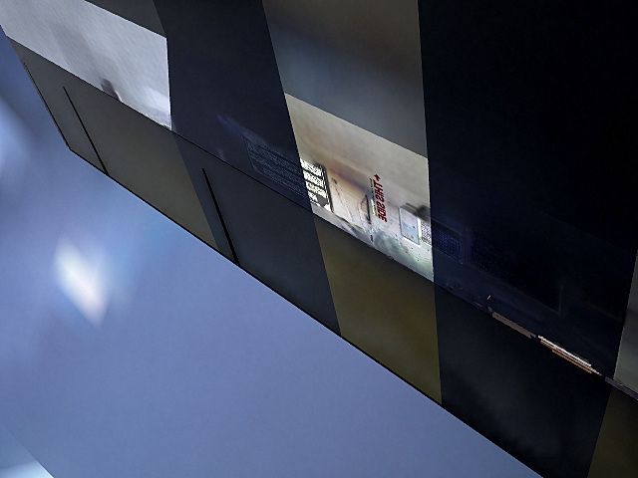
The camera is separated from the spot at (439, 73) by 1.6 m.
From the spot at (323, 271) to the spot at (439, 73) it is 1.3 m.
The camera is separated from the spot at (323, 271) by 2.7 m.
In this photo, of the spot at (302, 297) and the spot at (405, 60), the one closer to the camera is the spot at (405, 60).
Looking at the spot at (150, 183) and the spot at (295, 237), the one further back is the spot at (150, 183).
